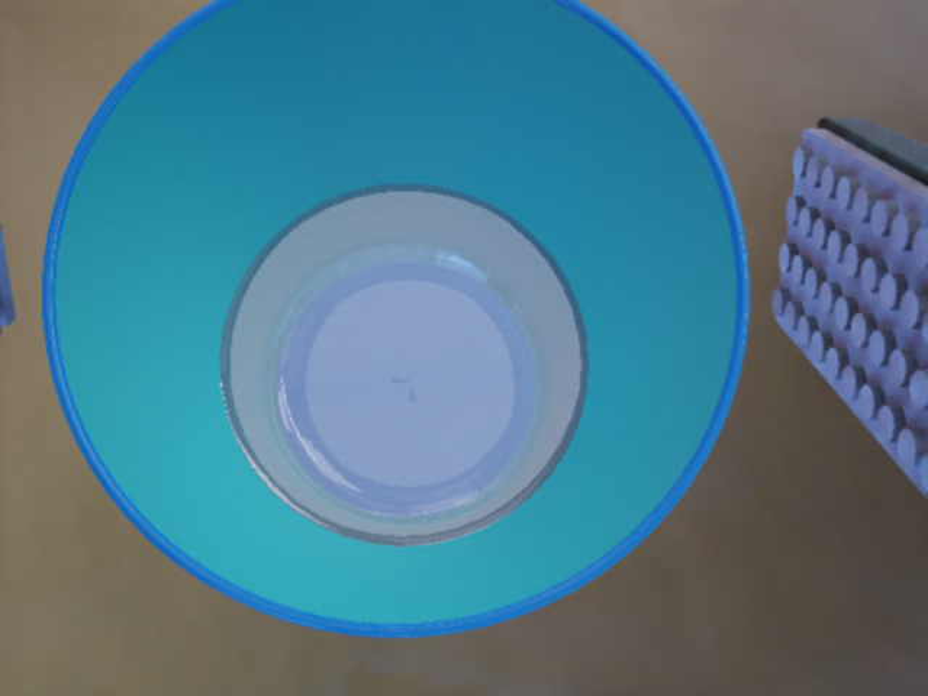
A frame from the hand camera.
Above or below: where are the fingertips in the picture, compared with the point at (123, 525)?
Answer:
above
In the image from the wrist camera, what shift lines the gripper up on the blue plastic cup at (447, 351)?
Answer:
right 6 mm, down 35 mm
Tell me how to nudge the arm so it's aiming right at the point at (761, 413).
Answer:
right 67 mm, down 58 mm
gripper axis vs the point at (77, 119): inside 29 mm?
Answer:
no
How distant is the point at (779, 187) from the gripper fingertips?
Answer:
110 mm
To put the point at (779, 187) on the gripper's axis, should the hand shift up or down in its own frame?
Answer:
down
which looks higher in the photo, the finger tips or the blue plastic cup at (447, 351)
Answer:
the finger tips
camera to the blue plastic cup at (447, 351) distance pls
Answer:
166 mm
